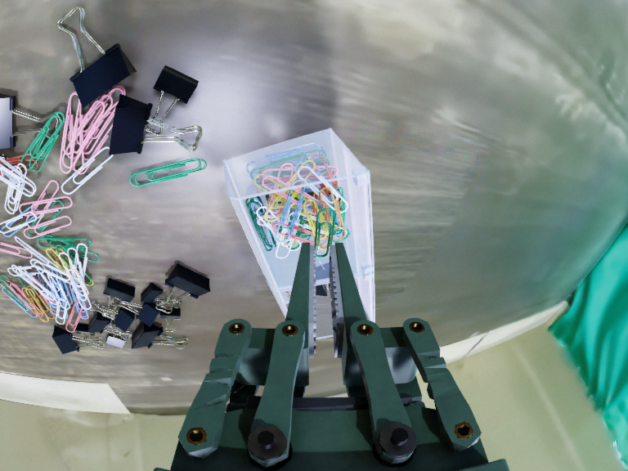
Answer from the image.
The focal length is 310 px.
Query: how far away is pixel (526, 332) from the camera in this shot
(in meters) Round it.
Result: about 0.80 meters
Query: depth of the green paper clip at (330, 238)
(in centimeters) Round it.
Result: about 17 centimeters
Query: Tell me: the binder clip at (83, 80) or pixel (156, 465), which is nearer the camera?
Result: the binder clip at (83, 80)
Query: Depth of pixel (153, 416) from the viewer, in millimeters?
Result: about 417 millimeters
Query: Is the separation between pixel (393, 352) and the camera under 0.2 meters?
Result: yes
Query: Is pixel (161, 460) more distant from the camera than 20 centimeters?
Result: yes
